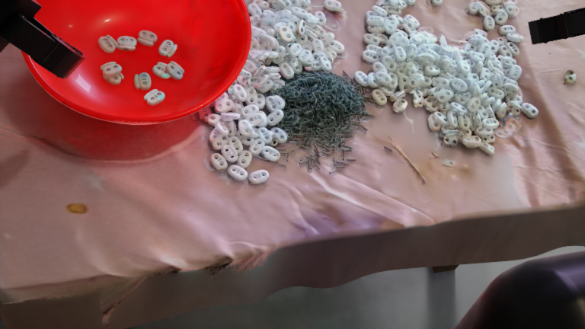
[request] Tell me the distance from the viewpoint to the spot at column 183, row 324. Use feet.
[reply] 5.1 feet
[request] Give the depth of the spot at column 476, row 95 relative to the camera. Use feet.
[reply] 3.3 feet
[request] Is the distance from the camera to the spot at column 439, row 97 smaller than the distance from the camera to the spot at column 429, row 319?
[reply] Yes
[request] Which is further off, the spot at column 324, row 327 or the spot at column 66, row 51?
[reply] The spot at column 324, row 327
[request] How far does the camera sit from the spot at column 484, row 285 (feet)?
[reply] 5.6 feet
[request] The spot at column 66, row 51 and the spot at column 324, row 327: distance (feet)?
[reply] 3.3 feet
